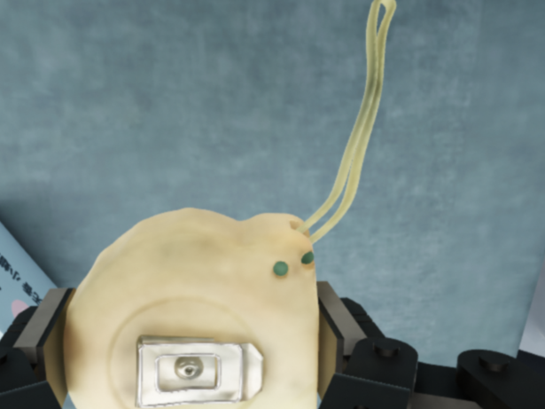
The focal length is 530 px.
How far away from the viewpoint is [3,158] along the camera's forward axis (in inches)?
10.82

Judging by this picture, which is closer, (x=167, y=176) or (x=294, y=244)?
(x=294, y=244)

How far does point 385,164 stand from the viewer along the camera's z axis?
319mm

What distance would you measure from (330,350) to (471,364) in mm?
29

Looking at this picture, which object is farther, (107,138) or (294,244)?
(107,138)

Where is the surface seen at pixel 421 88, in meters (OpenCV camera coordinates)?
(0.077, -0.061, 0.304)

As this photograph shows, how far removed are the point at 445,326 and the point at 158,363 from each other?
0.297 metres

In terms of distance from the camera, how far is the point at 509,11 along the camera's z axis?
0.967ft

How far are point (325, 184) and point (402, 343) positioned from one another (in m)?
0.207

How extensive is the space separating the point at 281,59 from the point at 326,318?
0.608ft

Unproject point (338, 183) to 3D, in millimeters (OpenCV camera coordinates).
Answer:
(18, -6, 163)

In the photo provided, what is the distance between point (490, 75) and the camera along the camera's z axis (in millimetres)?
308

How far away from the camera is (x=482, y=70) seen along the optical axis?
30.6 centimetres

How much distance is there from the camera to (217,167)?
0.301 m

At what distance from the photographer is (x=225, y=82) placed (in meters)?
0.281

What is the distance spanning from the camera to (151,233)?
128 millimetres
